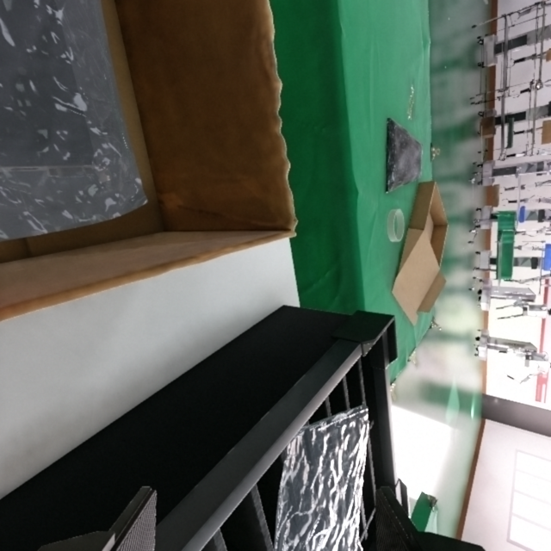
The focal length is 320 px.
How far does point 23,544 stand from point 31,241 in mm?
192

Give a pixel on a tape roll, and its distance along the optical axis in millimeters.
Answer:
[389, 220], 833 millimeters

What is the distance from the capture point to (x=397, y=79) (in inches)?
33.01

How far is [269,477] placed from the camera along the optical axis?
11.94 inches

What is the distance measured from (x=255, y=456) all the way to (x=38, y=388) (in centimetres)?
17.3

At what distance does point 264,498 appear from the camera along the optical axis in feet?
1.07

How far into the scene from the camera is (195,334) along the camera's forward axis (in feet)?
1.16

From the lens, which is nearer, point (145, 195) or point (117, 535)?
point (117, 535)

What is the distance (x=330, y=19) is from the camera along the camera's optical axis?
61.2cm

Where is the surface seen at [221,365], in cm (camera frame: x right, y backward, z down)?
(-5.8, -34.5, 9.7)

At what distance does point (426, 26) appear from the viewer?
99.3 centimetres

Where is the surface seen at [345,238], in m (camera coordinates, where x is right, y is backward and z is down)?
(0.161, -0.734, -0.086)

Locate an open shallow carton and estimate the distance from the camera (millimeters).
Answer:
[415, 263], 959 millimeters

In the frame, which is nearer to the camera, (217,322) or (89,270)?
(89,270)

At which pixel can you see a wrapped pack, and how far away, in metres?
(396, 165), 0.833 metres

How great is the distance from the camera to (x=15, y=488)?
9.32 inches

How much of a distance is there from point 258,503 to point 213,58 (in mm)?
332

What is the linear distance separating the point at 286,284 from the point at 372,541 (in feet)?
1.21

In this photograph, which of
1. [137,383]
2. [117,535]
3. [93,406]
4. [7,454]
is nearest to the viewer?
[117,535]

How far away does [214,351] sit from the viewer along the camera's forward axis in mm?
376
